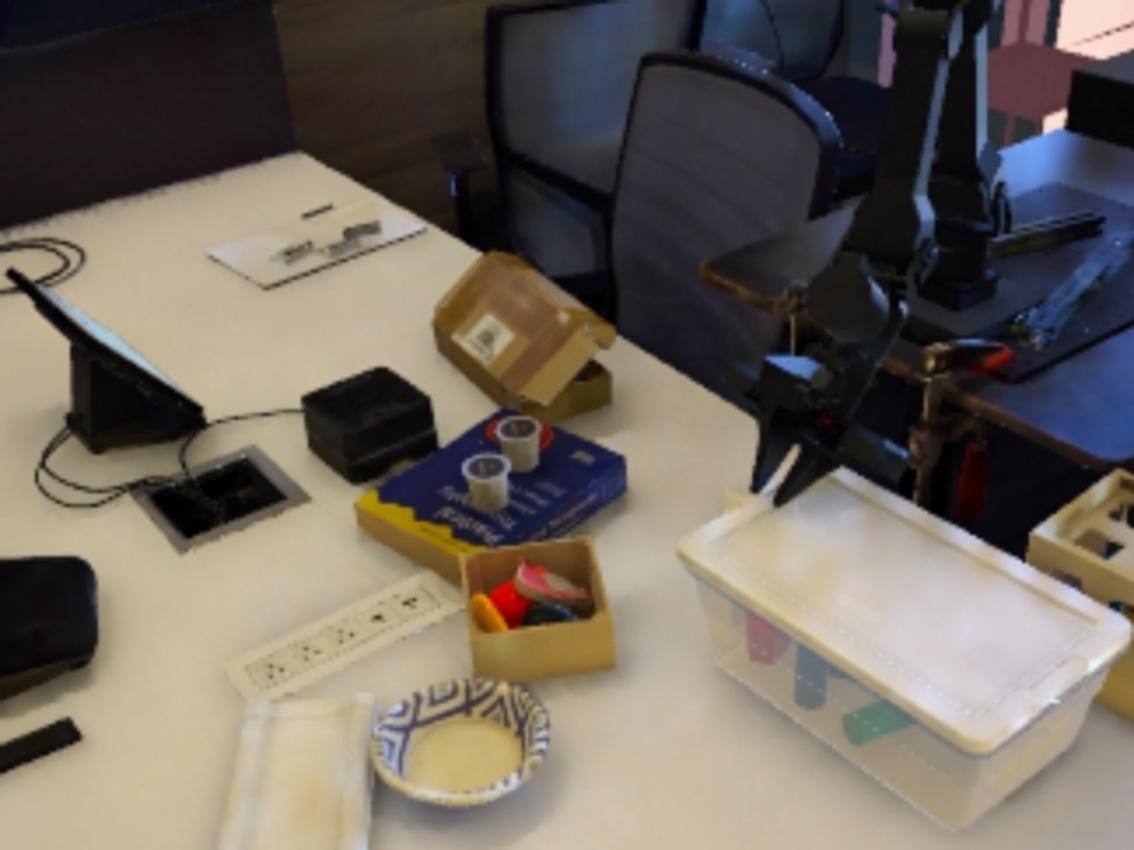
how wide the patterned bowl at x=453, y=757 is? A rough figure will do. Use a full sentence. The patterned bowl at x=453, y=757 measures 0.15 m across.
how far is the off-white rectangular slab at x=897, y=582 from the patterned bowl at x=453, y=757 in real life
A rough figure will do. Use a full sentence. The estimated distance from the off-white rectangular slab at x=897, y=582 to the patterned bowl at x=453, y=757 is 0.41 m.
how far away is the off-white rectangular slab at x=897, y=582 from the camera in this shot
A rough figure will do. Use a full sentence. In this image, the depth of the off-white rectangular slab at x=897, y=582 is roughly 1.13 m.
